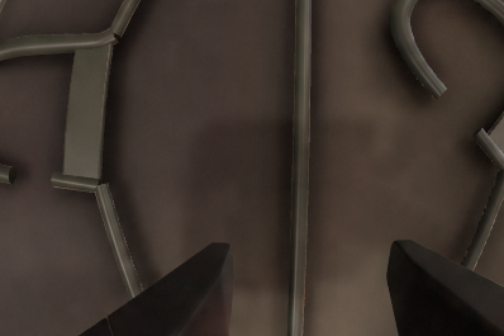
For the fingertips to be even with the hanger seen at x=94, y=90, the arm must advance 6.6 centimetres.
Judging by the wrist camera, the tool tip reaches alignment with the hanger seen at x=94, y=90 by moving up.
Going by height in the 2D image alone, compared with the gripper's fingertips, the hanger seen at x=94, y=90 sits higher.
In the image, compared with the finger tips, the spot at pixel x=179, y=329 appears lower.
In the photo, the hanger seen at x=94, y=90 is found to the left of the gripper.
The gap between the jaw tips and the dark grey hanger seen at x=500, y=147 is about 10.8 centimetres.
